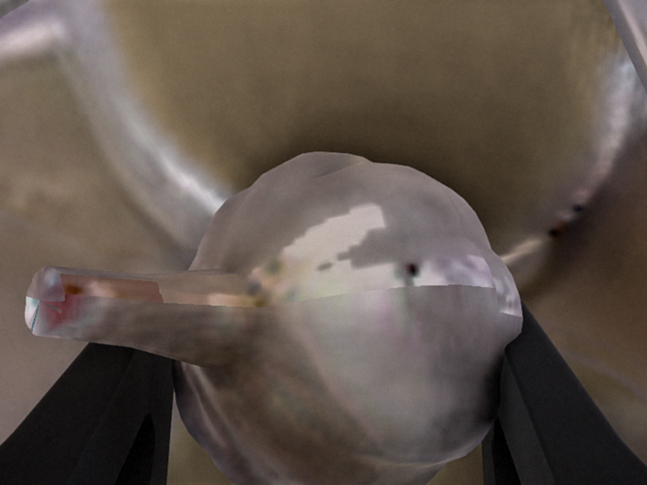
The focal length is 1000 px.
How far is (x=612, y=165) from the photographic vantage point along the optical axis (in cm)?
12.3

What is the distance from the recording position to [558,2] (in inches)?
4.48

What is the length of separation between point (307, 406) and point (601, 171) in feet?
0.164

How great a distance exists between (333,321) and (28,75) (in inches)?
2.51

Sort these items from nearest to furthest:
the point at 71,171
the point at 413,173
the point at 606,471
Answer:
the point at 606,471
the point at 413,173
the point at 71,171

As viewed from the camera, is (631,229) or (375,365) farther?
(631,229)

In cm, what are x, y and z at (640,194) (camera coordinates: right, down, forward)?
(3.9, -0.6, 12.4)

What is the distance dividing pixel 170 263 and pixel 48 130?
0.084ft

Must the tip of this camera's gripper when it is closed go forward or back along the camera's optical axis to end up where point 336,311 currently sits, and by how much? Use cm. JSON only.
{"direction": "back", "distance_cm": 2.5}

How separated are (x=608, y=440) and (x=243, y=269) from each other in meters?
0.040

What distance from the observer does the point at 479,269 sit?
0.338ft

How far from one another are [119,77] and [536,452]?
7.7cm

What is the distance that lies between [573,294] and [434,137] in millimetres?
29

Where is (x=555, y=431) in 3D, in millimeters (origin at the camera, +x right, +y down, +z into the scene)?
(21, 17, 90)

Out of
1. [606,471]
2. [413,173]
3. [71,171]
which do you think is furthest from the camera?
[71,171]

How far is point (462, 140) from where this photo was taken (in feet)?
0.420

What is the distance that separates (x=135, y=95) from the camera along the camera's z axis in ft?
0.450

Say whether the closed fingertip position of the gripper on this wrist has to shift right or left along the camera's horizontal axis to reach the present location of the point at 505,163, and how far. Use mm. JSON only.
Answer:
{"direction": "right", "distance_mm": 23}

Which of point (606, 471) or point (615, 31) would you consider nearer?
point (606, 471)

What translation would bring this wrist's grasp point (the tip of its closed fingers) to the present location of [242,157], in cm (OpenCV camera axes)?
(-1.1, -2.1, 1.5)

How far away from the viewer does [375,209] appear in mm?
103

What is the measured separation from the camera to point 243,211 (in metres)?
0.111

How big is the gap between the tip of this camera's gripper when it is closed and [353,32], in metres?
0.036

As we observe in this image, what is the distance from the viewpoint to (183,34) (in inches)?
5.18

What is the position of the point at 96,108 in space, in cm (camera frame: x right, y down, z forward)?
(-3.1, -1.8, 13.9)

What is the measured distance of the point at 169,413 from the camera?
125mm
